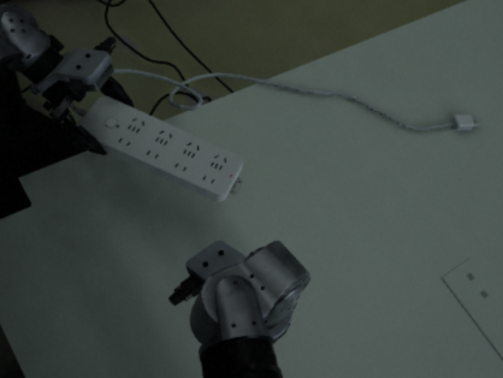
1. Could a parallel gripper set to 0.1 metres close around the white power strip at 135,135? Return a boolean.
True
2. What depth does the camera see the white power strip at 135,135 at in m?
0.845 metres.
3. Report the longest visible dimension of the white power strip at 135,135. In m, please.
0.239 metres.
